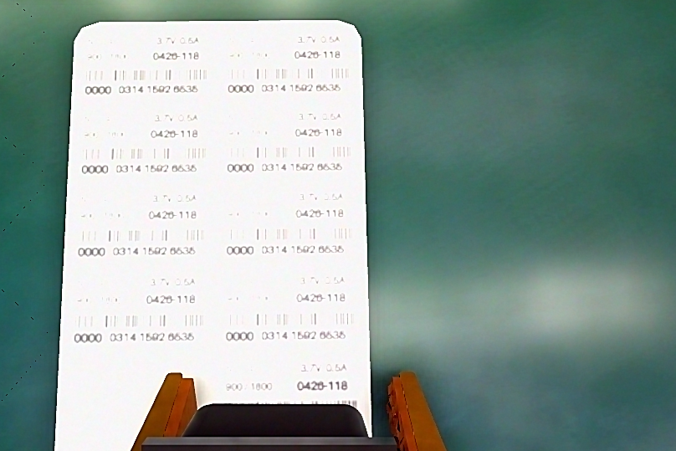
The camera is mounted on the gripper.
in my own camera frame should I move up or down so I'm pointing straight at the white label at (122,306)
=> Move up in the image.
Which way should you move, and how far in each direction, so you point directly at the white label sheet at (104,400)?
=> Shift 58 mm to the left and 11 mm down.
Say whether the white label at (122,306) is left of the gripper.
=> Yep
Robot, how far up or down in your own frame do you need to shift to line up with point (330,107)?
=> Roughly 65 mm up.
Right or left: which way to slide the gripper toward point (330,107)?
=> Going by the photo, right.
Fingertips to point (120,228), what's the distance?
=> Distance is 75 mm.
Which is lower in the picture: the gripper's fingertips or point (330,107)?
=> In the picture, the gripper's fingertips appear lower than point (330,107).
